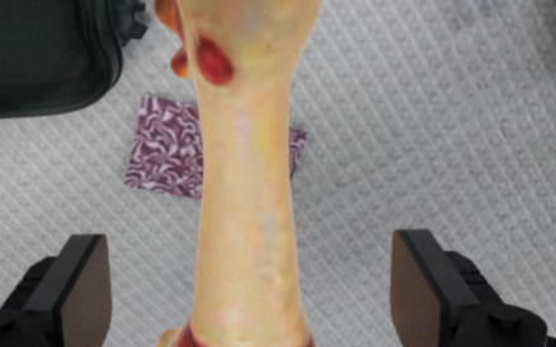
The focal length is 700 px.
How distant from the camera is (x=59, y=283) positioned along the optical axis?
12.4 centimetres

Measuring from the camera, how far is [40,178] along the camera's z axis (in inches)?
14.91

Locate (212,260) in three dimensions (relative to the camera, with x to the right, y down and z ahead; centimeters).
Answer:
(-1.9, 2.6, 20.7)

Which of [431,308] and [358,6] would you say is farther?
[358,6]

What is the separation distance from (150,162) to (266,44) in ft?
0.71

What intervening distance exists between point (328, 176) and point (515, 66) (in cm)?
11.0

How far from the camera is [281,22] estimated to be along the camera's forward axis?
6.43 inches

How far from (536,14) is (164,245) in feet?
0.77

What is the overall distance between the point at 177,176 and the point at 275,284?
180 mm

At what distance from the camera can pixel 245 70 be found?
17.1 centimetres

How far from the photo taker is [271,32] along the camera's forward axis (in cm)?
16.4

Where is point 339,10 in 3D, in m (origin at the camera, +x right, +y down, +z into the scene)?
(0.029, -0.077, 0.332)

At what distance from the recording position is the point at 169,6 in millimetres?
178

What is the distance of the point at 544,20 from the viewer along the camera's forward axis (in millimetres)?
341

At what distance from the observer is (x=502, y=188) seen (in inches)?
15.64

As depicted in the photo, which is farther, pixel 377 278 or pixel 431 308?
pixel 377 278

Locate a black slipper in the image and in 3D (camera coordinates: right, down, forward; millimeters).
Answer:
[0, 35], at (-126, -63, 310)

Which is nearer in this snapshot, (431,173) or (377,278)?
(431,173)
